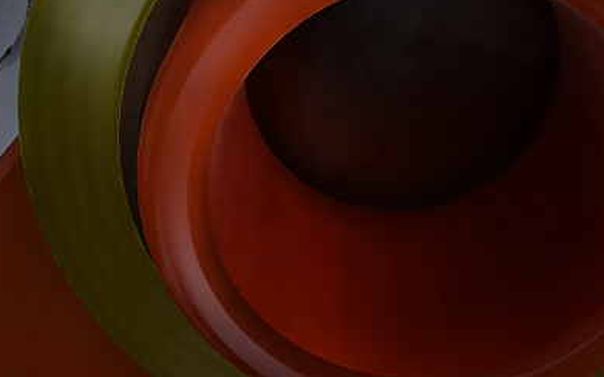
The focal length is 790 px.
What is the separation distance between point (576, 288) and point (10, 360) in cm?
7.4

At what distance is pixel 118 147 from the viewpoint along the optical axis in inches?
4.01

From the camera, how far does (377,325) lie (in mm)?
116

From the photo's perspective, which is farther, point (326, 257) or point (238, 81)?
point (326, 257)

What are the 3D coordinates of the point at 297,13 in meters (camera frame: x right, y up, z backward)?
(0.000, 0.018, -0.081)

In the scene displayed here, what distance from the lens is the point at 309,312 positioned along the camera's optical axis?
0.112 metres

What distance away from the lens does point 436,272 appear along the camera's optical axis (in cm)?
12.8

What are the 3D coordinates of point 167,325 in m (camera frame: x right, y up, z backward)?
(-0.019, -0.020, -0.114)

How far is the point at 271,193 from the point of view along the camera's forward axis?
13.0 cm

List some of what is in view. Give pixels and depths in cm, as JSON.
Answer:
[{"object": "orange tape dispenser", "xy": [234, 229], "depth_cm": 10.7}]

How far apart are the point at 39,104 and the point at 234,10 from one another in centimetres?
3.2

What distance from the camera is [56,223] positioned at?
0.107 meters

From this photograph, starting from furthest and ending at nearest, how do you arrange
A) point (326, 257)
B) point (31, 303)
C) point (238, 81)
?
point (326, 257) → point (31, 303) → point (238, 81)

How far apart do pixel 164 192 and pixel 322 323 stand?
0.033m

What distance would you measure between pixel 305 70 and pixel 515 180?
4.2 cm

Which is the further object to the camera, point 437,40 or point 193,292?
point 437,40

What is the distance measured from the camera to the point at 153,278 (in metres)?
0.111

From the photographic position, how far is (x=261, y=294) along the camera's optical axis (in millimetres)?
106
